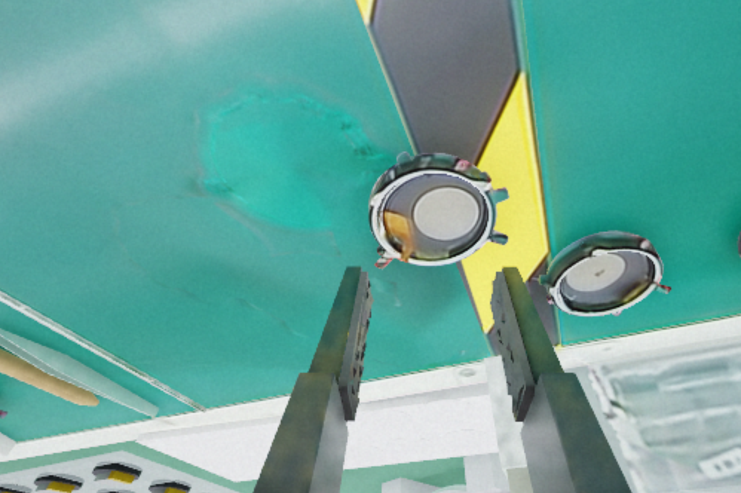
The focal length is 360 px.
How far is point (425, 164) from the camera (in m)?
0.119
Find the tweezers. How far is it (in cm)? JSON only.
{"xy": [43, 358], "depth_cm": 20.2}
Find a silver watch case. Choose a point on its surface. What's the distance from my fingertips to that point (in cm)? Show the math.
Where the fingertips would meet: pixel (431, 288), depth ≈ 11.3 cm
Silver watch case: pixel (446, 221), depth ≈ 14.3 cm
Forward = object depth - fingertip depth = 14.3 - 11.3 = 3.0 cm
Right of the fingertips ≈ 0.7 cm
Down from the fingertips ≈ -2.3 cm
Distance = √(forward² + right² + down²) = √(3.0² + 0.7² + (-2.3)²) = 3.8 cm
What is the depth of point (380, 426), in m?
0.278
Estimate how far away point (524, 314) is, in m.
0.093
